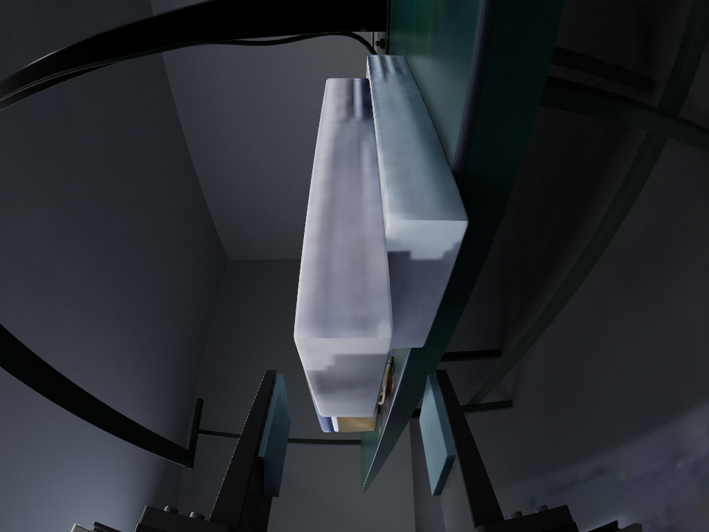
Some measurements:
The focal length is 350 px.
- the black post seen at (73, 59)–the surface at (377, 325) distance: 56.6 cm
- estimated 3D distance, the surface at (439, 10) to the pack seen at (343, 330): 15.5 cm
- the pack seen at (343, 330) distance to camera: 10.2 cm
